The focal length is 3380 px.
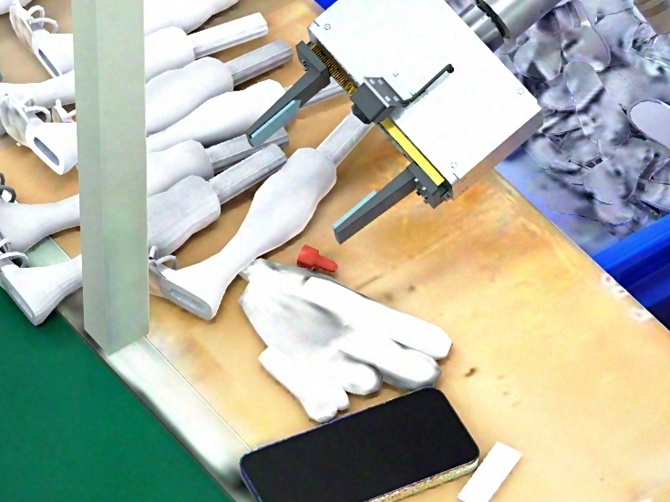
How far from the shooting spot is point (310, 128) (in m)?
2.56

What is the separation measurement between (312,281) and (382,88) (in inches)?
7.90

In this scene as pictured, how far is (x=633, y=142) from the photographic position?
2785mm

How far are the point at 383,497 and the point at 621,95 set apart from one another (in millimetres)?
621

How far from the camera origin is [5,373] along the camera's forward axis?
7.866 feet

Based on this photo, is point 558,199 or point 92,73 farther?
point 558,199

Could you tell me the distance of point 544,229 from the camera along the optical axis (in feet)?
8.19

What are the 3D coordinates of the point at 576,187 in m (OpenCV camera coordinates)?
(0.195, -0.052, 2.739)

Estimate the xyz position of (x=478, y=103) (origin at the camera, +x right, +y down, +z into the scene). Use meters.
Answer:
(0.097, -0.100, 2.302)

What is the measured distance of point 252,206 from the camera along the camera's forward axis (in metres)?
2.46

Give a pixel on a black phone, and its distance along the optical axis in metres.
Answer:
(323,486), 2.317 metres

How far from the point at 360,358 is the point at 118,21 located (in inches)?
13.86

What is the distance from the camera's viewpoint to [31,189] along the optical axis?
2506 millimetres

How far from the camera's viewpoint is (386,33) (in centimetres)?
231.8

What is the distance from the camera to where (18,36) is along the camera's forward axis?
2606 mm

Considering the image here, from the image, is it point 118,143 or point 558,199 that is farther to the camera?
point 558,199

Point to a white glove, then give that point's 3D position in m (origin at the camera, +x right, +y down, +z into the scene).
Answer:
[305,328], at (-0.021, 0.055, 2.405)

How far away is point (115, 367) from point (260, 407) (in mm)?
108

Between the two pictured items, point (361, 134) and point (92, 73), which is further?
point (361, 134)
